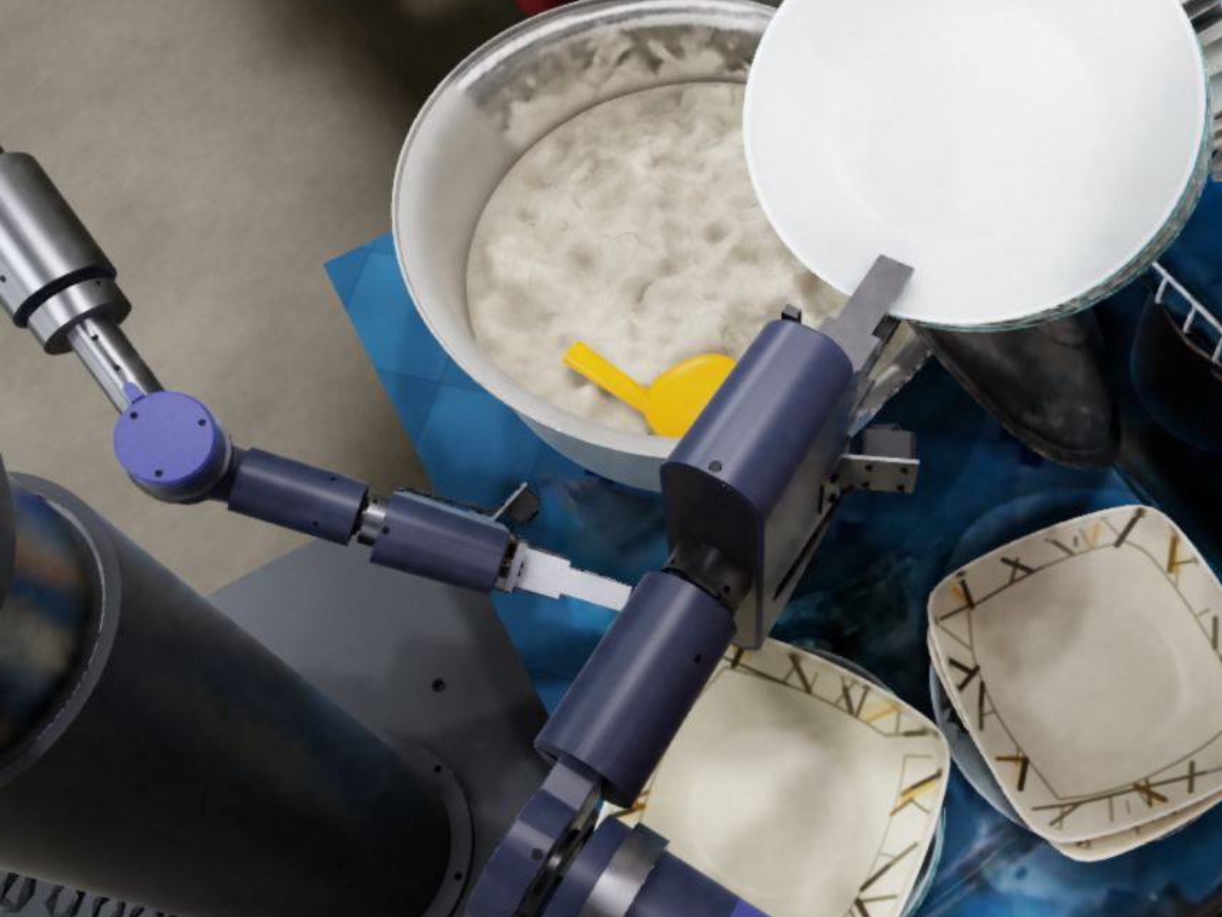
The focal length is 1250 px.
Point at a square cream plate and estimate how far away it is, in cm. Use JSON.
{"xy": [1077, 615], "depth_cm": 95.2}
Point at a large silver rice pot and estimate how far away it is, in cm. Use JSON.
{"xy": [660, 33], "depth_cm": 107.6}
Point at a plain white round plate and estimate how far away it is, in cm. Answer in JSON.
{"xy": [894, 57], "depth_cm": 65.3}
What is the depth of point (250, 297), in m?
1.817
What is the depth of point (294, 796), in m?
0.723
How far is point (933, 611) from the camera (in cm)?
94.2
